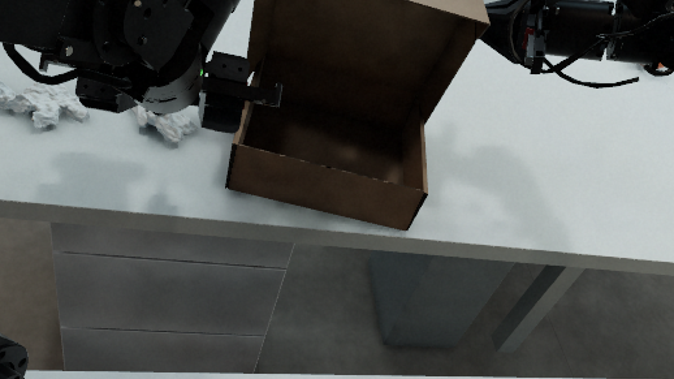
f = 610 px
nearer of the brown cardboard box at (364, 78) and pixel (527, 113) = brown cardboard box at (364, 78)
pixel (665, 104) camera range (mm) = 1075
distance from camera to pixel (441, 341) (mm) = 1486
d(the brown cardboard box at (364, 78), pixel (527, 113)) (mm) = 305
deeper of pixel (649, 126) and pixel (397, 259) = pixel (397, 259)
